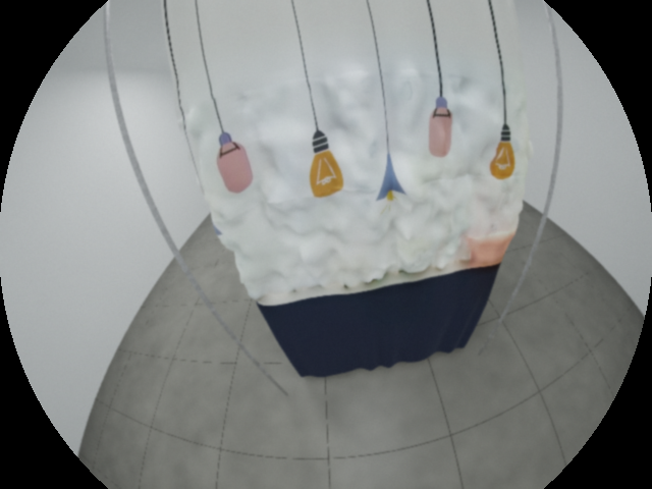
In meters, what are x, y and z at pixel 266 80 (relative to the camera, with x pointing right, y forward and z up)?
(-0.127, 0.380, 0.347)

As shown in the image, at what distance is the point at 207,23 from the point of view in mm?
259

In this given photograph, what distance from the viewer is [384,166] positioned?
500 mm

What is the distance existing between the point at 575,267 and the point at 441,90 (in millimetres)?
2300

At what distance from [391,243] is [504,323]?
1203 mm

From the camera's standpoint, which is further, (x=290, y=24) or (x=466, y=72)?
(x=466, y=72)

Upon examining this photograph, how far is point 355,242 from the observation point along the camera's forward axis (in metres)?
0.620

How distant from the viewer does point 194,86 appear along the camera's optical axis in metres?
0.340

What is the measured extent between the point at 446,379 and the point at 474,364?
0.645ft

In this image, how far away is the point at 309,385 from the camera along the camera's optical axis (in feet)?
3.610

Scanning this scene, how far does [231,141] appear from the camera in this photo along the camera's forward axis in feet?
1.414

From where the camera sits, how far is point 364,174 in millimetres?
483

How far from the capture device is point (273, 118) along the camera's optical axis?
429 mm

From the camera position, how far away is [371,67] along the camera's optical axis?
377mm

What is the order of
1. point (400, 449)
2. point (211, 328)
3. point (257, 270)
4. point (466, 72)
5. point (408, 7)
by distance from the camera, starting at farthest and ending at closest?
point (211, 328), point (400, 449), point (257, 270), point (466, 72), point (408, 7)

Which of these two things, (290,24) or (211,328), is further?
(211,328)

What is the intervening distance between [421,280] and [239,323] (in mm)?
1386

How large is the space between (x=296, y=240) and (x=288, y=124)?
311 millimetres

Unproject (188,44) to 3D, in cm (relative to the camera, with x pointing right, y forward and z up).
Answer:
(-29.4, 28.2, 43.0)

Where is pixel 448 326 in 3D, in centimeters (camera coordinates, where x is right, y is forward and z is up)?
(58.5, 91.6, -39.0)

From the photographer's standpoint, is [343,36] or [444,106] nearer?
[343,36]

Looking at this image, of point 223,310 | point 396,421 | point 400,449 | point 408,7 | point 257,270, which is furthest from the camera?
point 223,310

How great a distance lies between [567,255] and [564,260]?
132 millimetres
